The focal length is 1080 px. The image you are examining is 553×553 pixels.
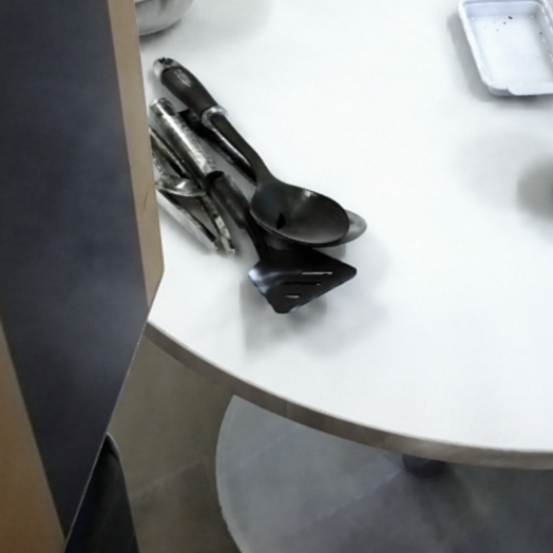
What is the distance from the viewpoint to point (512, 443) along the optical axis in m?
0.797

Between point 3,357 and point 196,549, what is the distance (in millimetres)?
1185

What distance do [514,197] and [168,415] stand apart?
86.1 cm

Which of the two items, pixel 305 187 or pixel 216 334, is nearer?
pixel 216 334

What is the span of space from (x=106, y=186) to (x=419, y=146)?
56.8 cm

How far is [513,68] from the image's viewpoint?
1103 millimetres

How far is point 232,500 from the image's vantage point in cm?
157.0

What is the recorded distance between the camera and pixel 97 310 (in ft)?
1.700

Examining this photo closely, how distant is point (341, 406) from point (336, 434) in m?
0.024

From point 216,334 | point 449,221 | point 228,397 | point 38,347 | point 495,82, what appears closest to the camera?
point 38,347

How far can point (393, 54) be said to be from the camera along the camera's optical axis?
112.2cm

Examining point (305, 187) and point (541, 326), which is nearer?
point (541, 326)

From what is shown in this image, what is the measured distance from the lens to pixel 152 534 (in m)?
1.551

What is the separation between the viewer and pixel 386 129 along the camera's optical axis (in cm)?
104.0

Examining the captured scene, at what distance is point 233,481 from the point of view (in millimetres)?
1591

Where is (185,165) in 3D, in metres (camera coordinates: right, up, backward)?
(-0.082, 0.101, -0.976)

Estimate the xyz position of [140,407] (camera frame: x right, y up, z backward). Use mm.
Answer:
(-213, -206, -1699)
